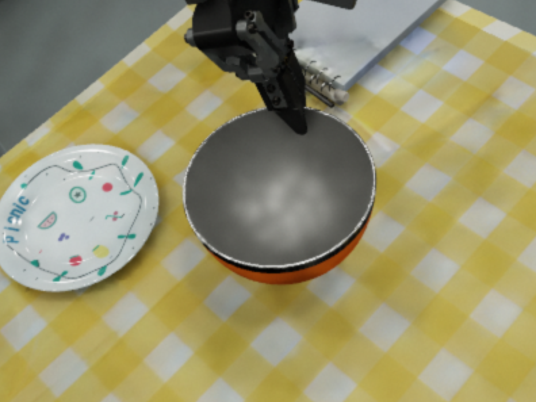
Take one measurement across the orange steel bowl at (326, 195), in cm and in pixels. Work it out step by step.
Actual size ≈ 12.3 cm
Opposite edges: (183, 195), (374, 195)
Apparent size = 374 − 183 = 191 px
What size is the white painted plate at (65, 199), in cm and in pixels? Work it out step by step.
Actual size ≈ 14.1 cm
Opposite edges: (13, 279), (136, 156)
Apparent size = √((136 − 13)² + (279 − 156)²) = 174 px
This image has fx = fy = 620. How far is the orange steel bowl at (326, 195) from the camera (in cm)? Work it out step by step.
Depth = focal length × actual size ÷ apparent size = 620 × 12.3 ÷ 191 = 39.9 cm
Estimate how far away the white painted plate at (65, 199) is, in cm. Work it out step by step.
Depth = focal length × actual size ÷ apparent size = 620 × 14.1 ÷ 174 = 50.2 cm
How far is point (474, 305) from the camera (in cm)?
46.1
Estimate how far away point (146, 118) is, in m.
0.580
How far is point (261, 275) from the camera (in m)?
0.373
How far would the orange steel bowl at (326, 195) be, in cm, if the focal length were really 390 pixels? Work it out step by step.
Depth = focal length × actual size ÷ apparent size = 390 × 12.3 ÷ 191 = 25.1 cm
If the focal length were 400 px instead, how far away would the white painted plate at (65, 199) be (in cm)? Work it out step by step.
Depth = focal length × actual size ÷ apparent size = 400 × 14.1 ÷ 174 = 32.4 cm
